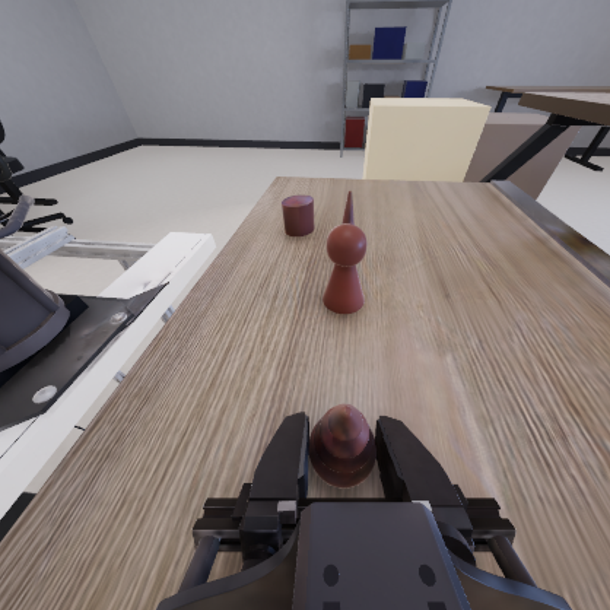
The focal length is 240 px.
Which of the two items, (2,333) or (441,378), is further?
(2,333)

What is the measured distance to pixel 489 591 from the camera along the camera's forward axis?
0.161 ft

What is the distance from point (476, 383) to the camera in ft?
0.491

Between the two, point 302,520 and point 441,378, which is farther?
point 441,378

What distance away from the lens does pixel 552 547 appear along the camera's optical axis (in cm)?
9.3

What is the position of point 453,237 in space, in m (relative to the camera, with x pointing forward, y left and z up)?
(0.286, -0.195, 0.087)

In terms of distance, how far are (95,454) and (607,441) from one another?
293mm

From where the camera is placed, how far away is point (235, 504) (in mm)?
82

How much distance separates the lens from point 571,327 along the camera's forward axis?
174mm

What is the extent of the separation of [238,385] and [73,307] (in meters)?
0.175

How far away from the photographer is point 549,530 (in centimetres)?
9.7

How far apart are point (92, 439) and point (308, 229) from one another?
0.881 feet

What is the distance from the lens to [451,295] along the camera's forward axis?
0.693 ft

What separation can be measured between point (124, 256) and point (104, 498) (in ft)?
1.133

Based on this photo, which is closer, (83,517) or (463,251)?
(83,517)

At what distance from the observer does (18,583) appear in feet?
0.361

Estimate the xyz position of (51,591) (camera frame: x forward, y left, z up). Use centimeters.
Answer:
(10.7, 10.3, -11.9)
